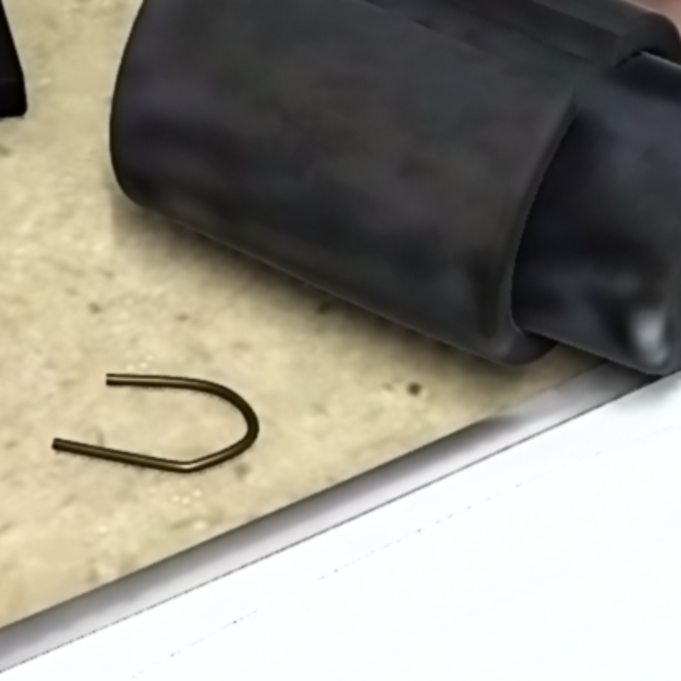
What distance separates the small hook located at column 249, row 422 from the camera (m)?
about 1.087 meters
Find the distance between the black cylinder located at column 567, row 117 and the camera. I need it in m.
about 1.038 meters
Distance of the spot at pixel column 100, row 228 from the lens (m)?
about 1.134 meters
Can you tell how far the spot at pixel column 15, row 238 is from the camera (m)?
about 1.133 meters
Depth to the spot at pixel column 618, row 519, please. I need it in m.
about 1.059 meters
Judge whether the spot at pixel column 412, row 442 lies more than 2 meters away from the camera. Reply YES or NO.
NO
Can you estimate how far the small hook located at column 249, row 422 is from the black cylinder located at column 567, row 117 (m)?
about 0.116 meters
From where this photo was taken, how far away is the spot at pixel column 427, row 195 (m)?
about 1.043 meters
